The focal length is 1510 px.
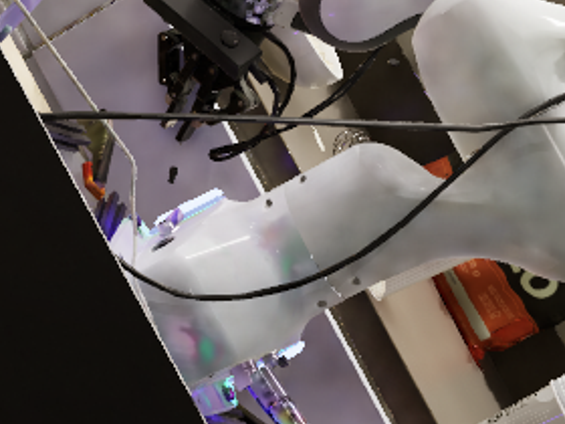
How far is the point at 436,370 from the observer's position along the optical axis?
1838mm

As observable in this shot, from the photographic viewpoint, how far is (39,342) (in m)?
0.59

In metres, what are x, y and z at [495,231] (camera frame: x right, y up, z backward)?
(0.165, -0.015, -1.202)

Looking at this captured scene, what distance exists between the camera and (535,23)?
1208 mm

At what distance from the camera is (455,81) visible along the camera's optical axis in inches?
47.62

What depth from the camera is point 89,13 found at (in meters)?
1.72

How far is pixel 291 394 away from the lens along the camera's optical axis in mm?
1691

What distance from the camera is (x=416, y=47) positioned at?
4.080 ft

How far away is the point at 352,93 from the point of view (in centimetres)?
228.7

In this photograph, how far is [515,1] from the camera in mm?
1217

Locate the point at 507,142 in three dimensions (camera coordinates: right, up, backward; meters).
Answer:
(0.173, 0.054, -1.193)

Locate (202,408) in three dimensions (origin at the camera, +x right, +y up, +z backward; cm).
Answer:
(-6.5, -15.9, -122.1)
